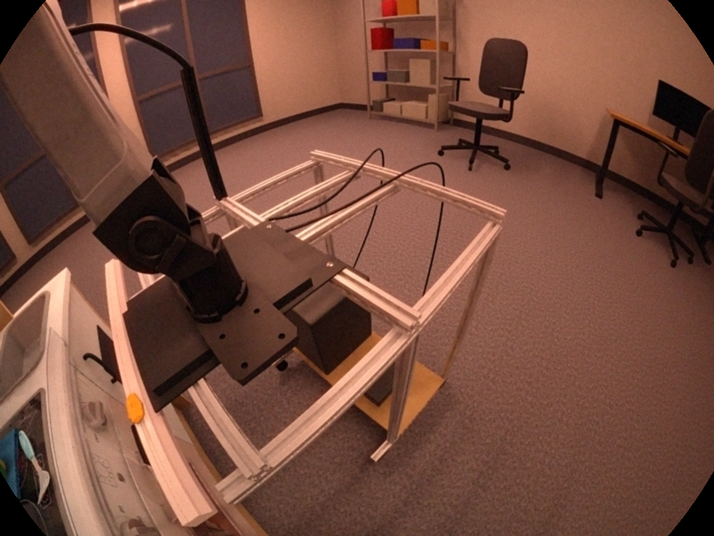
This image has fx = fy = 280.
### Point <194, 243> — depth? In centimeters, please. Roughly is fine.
Roughly 18 cm.

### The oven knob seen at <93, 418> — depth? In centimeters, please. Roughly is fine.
Roughly 22 cm.

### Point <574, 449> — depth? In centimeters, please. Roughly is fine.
Roughly 58 cm.

